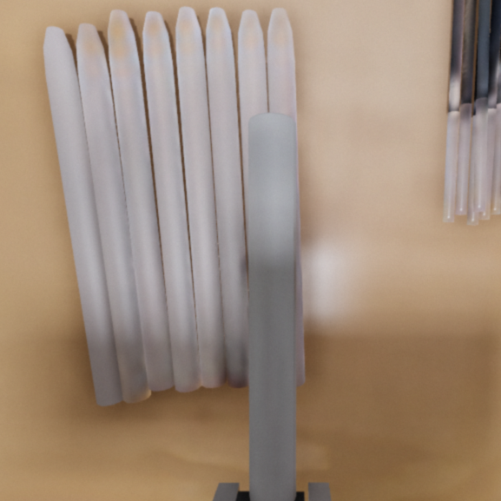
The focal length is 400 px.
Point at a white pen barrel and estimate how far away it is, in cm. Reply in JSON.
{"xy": [112, 184], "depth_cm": 12.9}
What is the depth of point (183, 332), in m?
0.133
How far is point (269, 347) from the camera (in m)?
0.072
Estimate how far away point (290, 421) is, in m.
0.074
